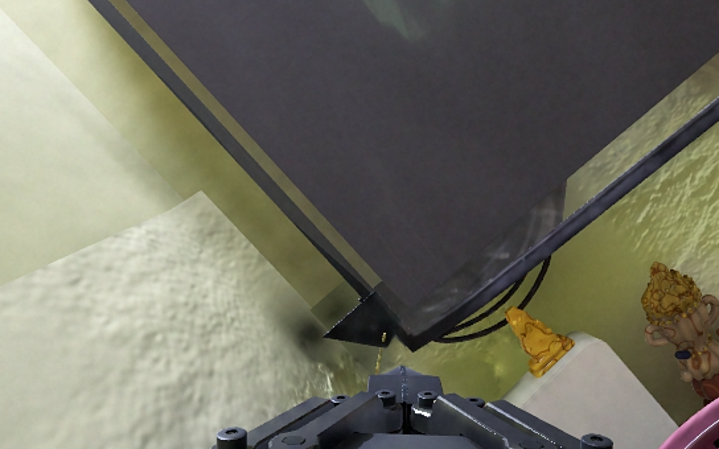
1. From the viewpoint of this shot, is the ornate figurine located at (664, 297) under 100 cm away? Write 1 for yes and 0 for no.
1
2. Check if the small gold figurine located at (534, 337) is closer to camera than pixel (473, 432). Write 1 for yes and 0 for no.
0
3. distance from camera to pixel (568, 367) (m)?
0.499
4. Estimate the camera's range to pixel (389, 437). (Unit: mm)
143
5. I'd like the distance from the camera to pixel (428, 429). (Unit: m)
0.159
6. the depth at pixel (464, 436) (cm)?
14.6
